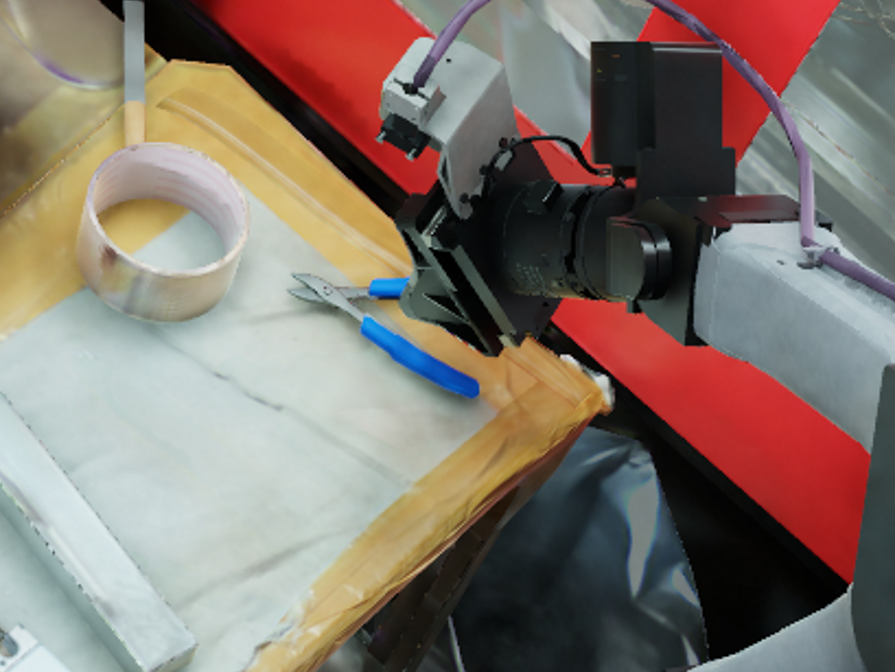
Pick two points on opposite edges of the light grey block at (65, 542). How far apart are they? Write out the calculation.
Actual size ≈ 3.7 cm
Opposite edges: (41, 562), (100, 516)
Apparent size = √((100 − 41)² + (562 − 516)²) = 75 px
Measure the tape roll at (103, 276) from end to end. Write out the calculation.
Actual size ≈ 10.0 cm
Opposite edges: (132, 317), (189, 146)
Apparent size = √((189 − 132)² + (317 − 146)²) = 180 px
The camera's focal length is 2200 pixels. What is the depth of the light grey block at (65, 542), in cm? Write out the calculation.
Depth = focal length × actual size ÷ apparent size = 2200 × 3.7 ÷ 75 = 108.5 cm
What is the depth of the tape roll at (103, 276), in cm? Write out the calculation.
Depth = focal length × actual size ÷ apparent size = 2200 × 10.0 ÷ 180 = 122.2 cm
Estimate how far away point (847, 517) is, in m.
1.284
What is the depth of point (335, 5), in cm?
127.0
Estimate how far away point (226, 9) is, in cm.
133.1
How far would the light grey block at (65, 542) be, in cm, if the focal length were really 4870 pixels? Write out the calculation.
Depth = focal length × actual size ÷ apparent size = 4870 × 3.7 ÷ 75 = 240.3 cm
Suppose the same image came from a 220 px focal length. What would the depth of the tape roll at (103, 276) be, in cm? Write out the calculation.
Depth = focal length × actual size ÷ apparent size = 220 × 10.0 ÷ 180 = 12.2 cm
